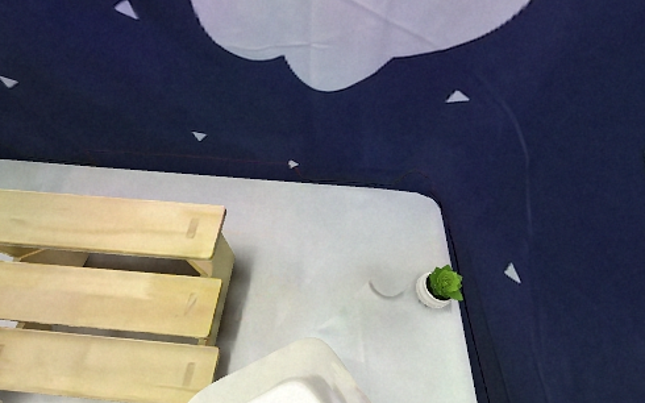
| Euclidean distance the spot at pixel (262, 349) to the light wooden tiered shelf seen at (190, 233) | 211 mm |
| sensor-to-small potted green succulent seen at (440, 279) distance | 402 mm |
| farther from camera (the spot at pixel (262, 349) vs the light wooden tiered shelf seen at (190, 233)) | The spot at pixel (262, 349) |
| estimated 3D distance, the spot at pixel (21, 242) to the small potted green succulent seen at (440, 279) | 512 mm |
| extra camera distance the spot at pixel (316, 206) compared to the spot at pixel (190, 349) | 187 mm |
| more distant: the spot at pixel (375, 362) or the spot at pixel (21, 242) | The spot at pixel (375, 362) |
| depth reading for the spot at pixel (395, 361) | 400 mm |
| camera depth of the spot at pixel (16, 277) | 314 mm |
